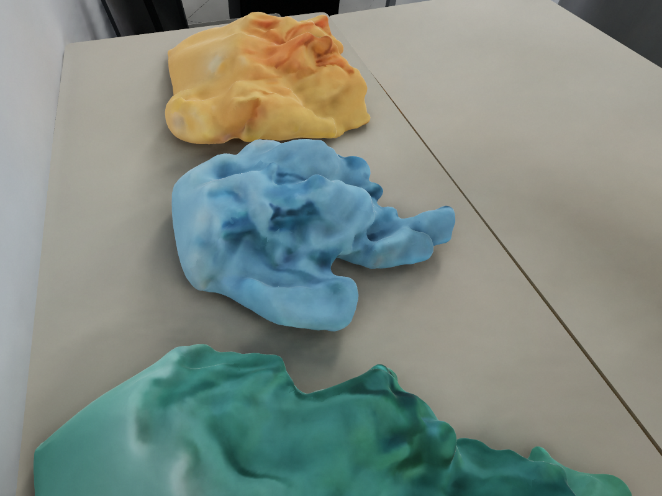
Quick one: depth of the light blue cloth at pixel x=243, y=251 (centimetres)? Answer: About 35.6 cm.
how far away is the yellow cloth at pixel x=254, y=76 from the camera in this shot
In centimetres, please. Answer: About 47.8 cm.
Before I pick it up, is the yellow cloth at pixel x=254, y=76 wider than 55 cm? (Y/N) Answer: N.
